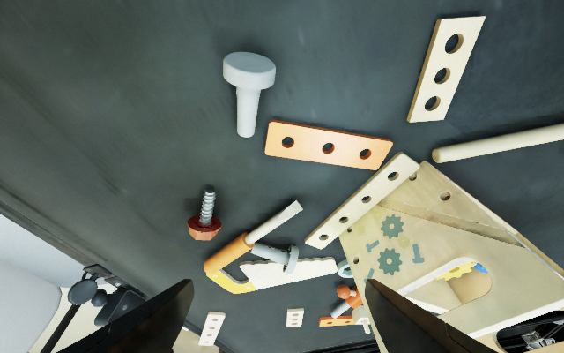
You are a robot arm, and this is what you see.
Question: Estimate the distance from the camera to the long wooden strip near column 349, row 209. Round it. Say it as you would aloud.
Answer: Twenty-four centimetres.

Question: how far ahead along the gripper direction is the saw near column 272, row 275
Round it. Say it as you would aloud.
Answer: Sixteen centimetres.

Question: how much do i slide the jaws over and up or down so they're lined up on the hammer near column 515, row 139
Round it. Say it as you would aloud.
Answer: Right by twenty centimetres and up by six centimetres.

Question: How far forward of the tool tip is the screwdriver near column 226, row 257, along the tool axis? Round it. Say it as you would aloud.
Answer: Twelve centimetres.

Question: Which way should you move, and how far in each direction, so you point directly at the grey screw near column 252, row 69? Round it. Say it as you would aloud.
Answer: Left by two centimetres and up by eleven centimetres.

Question: Is the orange strip near column 341, row 153 positioned less than 7 centimetres from the arm's fingertips?
Answer: No.

Question: Is the robot's tool lined up with the screwdriver near column 226, row 257, allowing 5 centimetres of error?
Answer: No.

